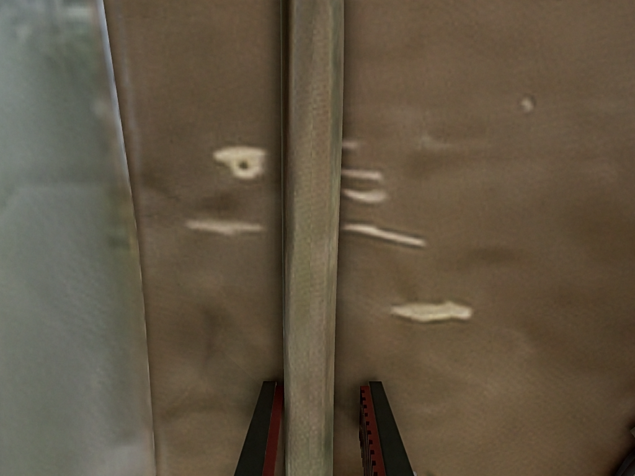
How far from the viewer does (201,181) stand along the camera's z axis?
0.492 feet

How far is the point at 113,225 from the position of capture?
0.488 ft

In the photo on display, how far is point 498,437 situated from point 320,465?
0.069 meters

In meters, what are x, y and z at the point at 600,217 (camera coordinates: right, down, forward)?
(0.096, -0.007, 0.156)

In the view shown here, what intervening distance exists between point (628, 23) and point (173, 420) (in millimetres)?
201

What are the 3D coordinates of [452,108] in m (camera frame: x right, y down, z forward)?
(0.043, -0.041, 0.147)

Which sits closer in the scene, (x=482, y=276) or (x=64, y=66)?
(x=64, y=66)

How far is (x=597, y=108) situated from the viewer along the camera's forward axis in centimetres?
14.9

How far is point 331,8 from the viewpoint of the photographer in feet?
0.422

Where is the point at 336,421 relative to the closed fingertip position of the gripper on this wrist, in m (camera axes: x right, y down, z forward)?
(0.005, 0.005, 0.006)

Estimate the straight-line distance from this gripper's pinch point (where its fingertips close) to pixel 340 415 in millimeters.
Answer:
9

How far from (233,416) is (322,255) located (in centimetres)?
7.3

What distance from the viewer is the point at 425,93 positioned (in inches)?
5.76

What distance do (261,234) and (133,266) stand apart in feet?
0.142

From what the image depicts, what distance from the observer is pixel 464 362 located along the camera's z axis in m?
0.165

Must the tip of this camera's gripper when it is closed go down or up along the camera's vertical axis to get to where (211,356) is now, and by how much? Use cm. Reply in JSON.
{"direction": "up", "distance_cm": 2.0}

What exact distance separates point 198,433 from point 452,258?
0.111 meters

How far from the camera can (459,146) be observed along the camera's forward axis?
0.150 m

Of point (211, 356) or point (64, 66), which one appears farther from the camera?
point (211, 356)

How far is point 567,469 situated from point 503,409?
0.037 meters

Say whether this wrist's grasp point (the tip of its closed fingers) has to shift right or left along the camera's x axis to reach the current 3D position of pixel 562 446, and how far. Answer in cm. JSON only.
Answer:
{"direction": "right", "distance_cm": 9.0}

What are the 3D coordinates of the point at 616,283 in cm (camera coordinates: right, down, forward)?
(10.4, 1.6, 16.1)

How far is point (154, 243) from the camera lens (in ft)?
0.504

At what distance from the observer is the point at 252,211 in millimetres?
152
